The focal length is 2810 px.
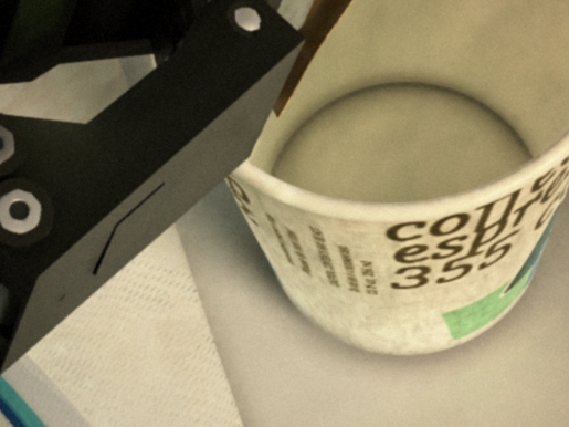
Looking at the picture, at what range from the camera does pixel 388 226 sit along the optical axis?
483 millimetres

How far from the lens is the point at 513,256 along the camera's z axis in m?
0.532

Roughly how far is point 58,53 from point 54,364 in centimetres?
19.9

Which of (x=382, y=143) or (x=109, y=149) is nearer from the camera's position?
(x=109, y=149)

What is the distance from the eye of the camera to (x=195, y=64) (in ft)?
1.202

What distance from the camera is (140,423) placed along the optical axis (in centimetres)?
57.6

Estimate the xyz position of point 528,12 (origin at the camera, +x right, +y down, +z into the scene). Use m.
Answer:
(0.048, -0.039, 0.550)

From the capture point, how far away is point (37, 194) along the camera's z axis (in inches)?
13.66

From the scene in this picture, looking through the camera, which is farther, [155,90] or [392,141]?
[392,141]

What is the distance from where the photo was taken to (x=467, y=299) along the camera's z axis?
1.788 feet

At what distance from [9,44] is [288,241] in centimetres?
14.0

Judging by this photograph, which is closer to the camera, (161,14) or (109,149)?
(109,149)

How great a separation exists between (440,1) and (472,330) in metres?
0.067

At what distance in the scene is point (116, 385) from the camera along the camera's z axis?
1.903 ft

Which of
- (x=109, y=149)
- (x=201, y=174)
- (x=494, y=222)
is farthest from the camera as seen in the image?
(x=494, y=222)

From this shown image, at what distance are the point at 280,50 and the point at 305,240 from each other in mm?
138

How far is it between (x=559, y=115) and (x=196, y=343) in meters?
0.090

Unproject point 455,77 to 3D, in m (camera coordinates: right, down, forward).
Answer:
(0.036, -0.028, 0.590)

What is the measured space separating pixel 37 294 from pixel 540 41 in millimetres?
225

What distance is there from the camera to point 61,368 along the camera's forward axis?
22.90 inches

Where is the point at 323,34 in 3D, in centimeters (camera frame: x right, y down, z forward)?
(0.6, -2.8, 43.9)

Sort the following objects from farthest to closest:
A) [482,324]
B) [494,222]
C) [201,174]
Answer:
1. [482,324]
2. [494,222]
3. [201,174]

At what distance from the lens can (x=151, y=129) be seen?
35.9 centimetres
